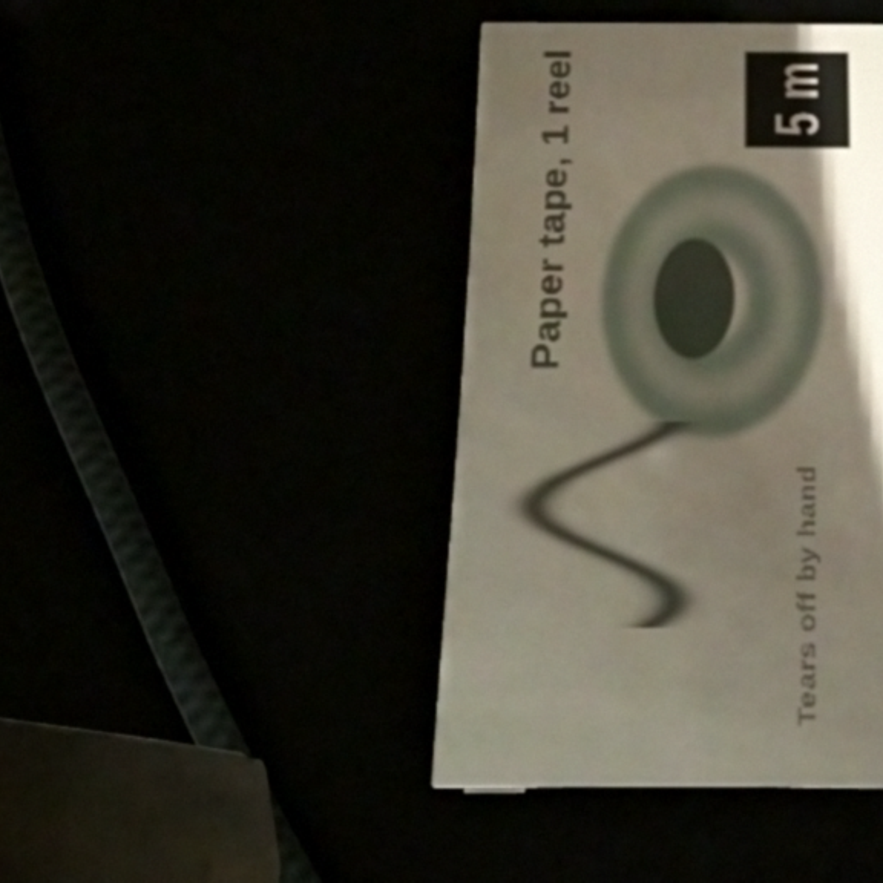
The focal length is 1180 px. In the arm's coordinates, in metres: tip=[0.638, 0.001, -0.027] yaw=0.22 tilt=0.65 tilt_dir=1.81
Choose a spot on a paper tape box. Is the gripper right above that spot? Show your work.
Paper tape box: at (663, 544)
Where the gripper would land: (657, 782)
Offset right in the picture: about 0.001 m
Offset up in the picture: about 0.024 m
Picture right, in the arm's axes = (cos(yaw), sin(yaw)) = (cos(0.22), sin(0.22)) = (0.976, 0.218)
Picture up, in the arm's axes = (-sin(yaw), cos(yaw)) = (-0.218, 0.976)
Move = offset right * picture right + offset up * picture up = 0.001 * (0.976, 0.218) + 0.024 * (-0.218, 0.976) = (-0.004, 0.024) m
Goal = tip + move = (0.638, 0.001) + (-0.004, 0.024) = (0.634, 0.025) m
Length of the move = sqrt((-0.004)^2 + 0.024^2) = 0.024 m
Lined up (within 0.02 m)? 0.024 >= 0.02, so no
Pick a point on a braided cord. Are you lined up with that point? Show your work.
Braided cord: at (65, 387)
Where the gripper would land: (657, 782)
Offset right in the picture: about -0.069 m
Offset up in the picture: about 0.045 m
Picture right, in the arm's axes = (cos(yaw), sin(yaw)) = (cos(0.22), sin(0.22)) = (0.976, 0.218)
Picture up, in the arm's axes = (-sin(yaw), cos(yaw)) = (-0.218, 0.976)
Move = offset right * picture right + offset up * picture up = -0.069 * (0.976, 0.218) + 0.045 * (-0.218, 0.976) = (-0.077, 0.029) m
Goal = tip + move = (0.638, 0.001) + (-0.077, 0.029) = (0.561, 0.030) m
Length of the move = sqrt((-0.077)^2 + 0.029^2) = 0.082 m
Lined up (within 0.02 m)? 0.082 >= 0.02, so no
